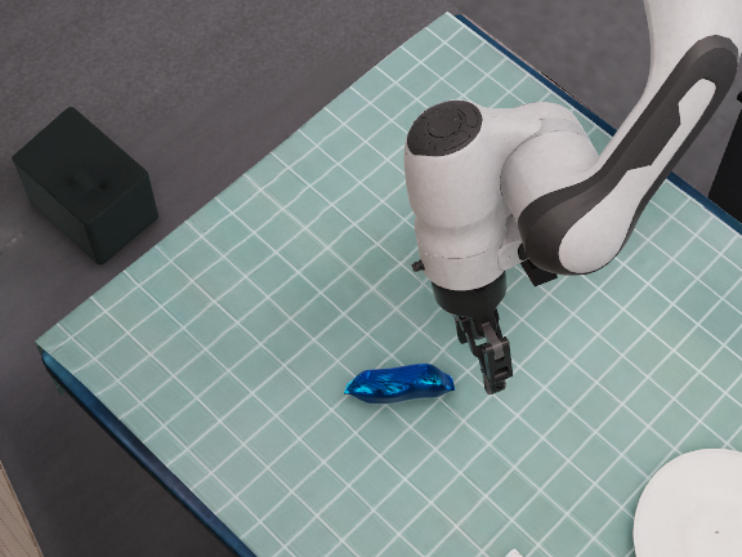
What is the width of the black case?
Answer:
25 cm
Tell me: the black case or the blue snack packet, which is nearer the camera?
Answer:
the blue snack packet
